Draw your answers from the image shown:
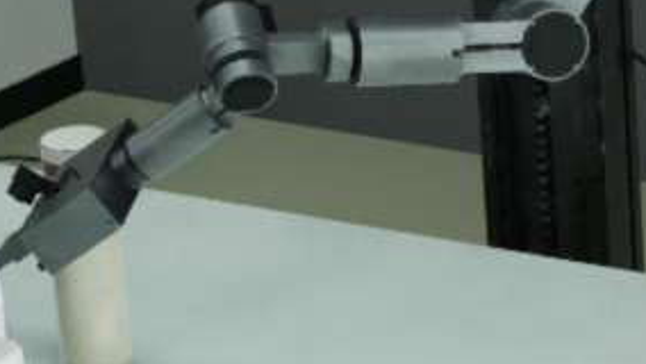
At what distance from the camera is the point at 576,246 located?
425.8 centimetres

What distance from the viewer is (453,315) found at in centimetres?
389.8

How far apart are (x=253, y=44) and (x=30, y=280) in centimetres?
61.7

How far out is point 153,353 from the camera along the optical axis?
3.865m

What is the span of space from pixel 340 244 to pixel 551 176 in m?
0.255

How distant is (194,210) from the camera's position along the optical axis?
13.787 ft

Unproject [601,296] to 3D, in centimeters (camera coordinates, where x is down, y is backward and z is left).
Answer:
(10.6, -391.2, -25.6)

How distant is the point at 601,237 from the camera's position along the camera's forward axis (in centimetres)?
419.1

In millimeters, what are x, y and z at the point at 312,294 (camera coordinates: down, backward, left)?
(105, -3970, 10)

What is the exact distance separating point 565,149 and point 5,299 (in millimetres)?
598

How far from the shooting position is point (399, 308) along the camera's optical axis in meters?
3.923

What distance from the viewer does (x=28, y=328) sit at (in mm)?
3944

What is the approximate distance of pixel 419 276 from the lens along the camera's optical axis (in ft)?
13.100

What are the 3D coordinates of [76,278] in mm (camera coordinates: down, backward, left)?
(86, -3789, 221)

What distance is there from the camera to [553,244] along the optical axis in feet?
13.902

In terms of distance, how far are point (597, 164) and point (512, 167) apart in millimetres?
124
